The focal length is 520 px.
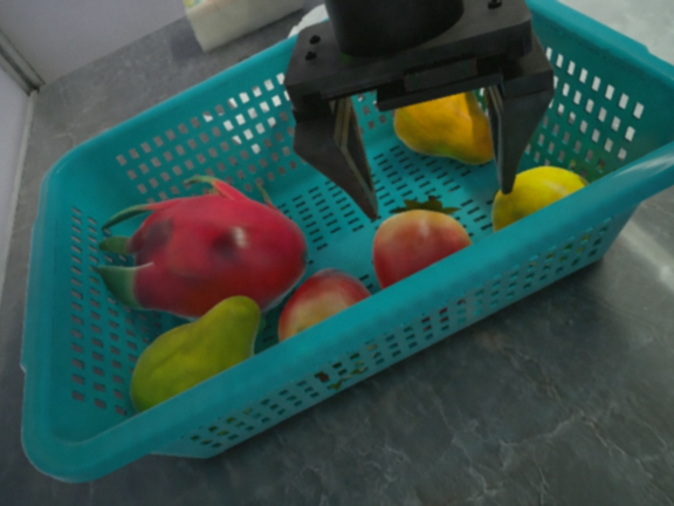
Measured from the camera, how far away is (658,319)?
28.9 centimetres

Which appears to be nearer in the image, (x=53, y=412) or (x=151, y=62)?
(x=53, y=412)

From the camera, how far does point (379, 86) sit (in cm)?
23.1

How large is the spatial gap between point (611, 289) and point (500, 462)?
4.79 inches

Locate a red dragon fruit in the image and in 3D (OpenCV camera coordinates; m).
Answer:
[205, 233], at (-0.080, -0.012, 0.313)

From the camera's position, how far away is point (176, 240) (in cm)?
31.7

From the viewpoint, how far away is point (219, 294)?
319 mm

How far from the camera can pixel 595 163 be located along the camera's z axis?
30.9 centimetres

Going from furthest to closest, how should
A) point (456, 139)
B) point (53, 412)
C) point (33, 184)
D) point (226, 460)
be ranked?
point (33, 184) → point (456, 139) → point (226, 460) → point (53, 412)

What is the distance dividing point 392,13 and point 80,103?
628 mm

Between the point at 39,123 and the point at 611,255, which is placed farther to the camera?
the point at 39,123

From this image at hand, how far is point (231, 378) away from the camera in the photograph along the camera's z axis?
8.55 inches

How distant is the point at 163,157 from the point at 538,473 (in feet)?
1.086

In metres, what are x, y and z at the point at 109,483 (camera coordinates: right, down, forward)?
(-0.145, 0.146, 0.328)

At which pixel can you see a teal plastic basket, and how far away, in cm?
[94,185], 39.5 cm

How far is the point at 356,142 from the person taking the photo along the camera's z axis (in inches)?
11.35

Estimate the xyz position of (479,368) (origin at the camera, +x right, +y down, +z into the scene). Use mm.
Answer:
(82, 67, 302)

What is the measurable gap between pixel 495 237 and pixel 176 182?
28.0cm

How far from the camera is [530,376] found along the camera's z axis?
29.0 cm
